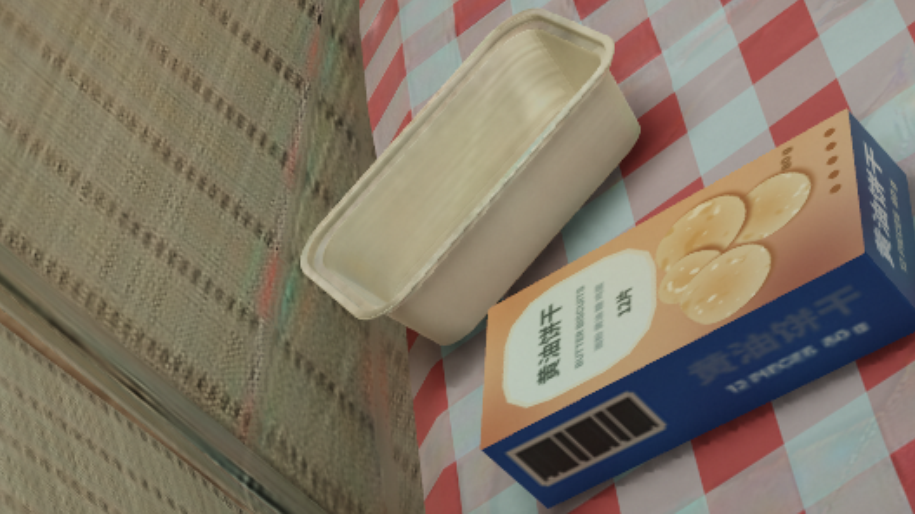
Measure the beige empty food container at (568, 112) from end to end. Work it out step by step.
True size: about 18.3 cm
Endpoints: (359, 319), (607, 36)
Apparent size = sqrt((607 - 359)^2 + (319 - 36)^2) = 376 px
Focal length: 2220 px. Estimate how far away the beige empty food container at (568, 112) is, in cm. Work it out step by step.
Depth = focal length * true size / apparent size = 2220 * 18.3 / 376 = 108.0 cm
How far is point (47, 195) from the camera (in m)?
1.300
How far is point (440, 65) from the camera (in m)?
1.299
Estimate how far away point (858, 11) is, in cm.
104.7
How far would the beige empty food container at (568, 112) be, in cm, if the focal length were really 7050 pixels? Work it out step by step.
Depth = focal length * true size / apparent size = 7050 * 18.3 / 376 = 343.1 cm
